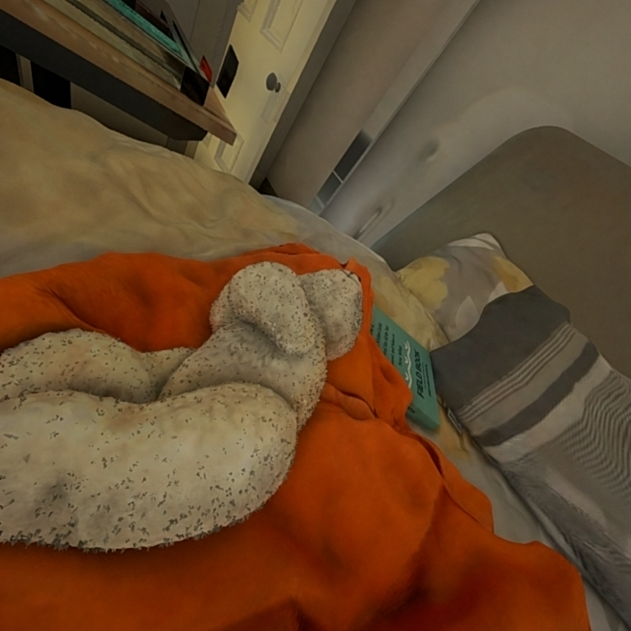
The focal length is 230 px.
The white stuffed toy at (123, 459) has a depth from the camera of 6cm.
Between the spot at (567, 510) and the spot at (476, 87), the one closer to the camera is the spot at (567, 510).
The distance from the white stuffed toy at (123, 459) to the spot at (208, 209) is 32cm.
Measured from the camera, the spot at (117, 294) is 14cm away.
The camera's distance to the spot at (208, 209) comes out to 30cm.
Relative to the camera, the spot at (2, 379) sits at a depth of 8cm.
